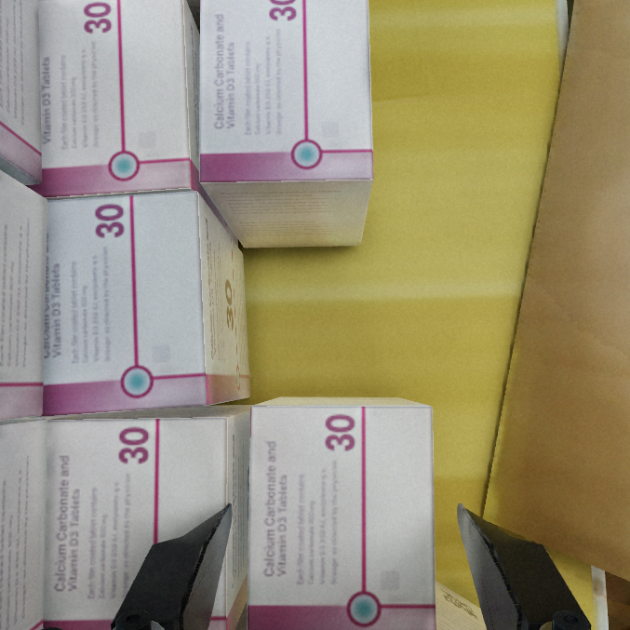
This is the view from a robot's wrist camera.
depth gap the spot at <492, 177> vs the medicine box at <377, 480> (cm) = 10.3
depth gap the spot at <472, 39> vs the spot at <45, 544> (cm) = 10.9
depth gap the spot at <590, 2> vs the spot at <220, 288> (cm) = 6.5
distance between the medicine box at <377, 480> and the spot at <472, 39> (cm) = 20.8
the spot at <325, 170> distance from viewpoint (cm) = 18.9
